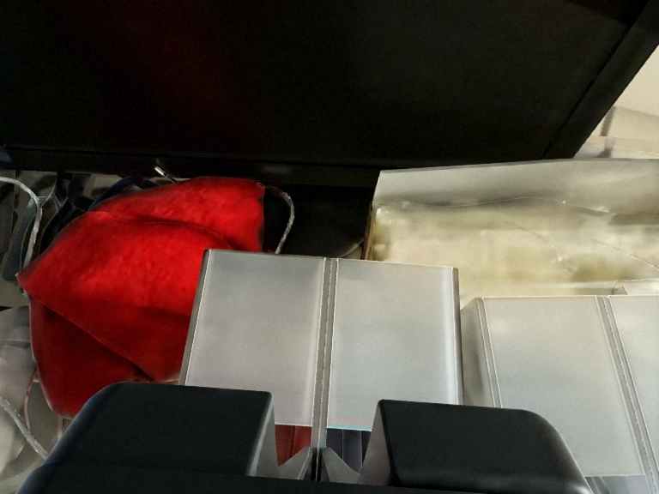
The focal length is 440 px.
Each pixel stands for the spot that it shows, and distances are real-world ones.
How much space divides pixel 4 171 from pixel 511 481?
0.44 metres

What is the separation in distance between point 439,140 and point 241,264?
0.650 feet

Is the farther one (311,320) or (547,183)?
(547,183)

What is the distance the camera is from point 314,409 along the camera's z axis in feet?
0.49

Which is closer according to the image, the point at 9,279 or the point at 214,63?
the point at 214,63

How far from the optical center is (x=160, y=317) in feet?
0.89

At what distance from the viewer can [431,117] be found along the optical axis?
0.29 metres

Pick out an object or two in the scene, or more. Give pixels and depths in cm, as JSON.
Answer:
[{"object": "white cable", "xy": [33, 198], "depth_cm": 32.8}]

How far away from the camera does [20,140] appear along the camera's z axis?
12.27 inches

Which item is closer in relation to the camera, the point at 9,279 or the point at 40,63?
the point at 40,63

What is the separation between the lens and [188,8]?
0.23 metres

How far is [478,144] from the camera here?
31.4cm

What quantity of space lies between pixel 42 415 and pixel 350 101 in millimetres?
309

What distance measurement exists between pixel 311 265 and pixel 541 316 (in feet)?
0.29

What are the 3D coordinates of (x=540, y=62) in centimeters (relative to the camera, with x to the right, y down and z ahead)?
(12.4, -10.9, 25.9)

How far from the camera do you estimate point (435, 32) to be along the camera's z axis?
9.59 inches

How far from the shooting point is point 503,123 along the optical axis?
0.977ft

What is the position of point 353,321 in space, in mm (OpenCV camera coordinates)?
(9, 27, 163)
